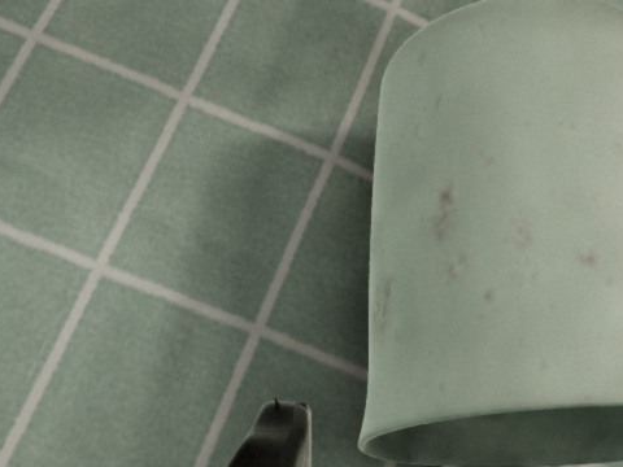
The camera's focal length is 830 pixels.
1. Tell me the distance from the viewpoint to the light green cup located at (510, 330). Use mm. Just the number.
130
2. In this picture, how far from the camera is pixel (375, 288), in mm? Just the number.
159
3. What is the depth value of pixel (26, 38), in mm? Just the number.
205
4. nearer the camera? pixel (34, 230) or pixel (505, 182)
pixel (505, 182)
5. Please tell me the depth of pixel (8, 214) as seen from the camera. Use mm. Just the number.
191
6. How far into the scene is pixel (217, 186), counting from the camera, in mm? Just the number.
199
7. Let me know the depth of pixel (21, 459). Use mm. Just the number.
177
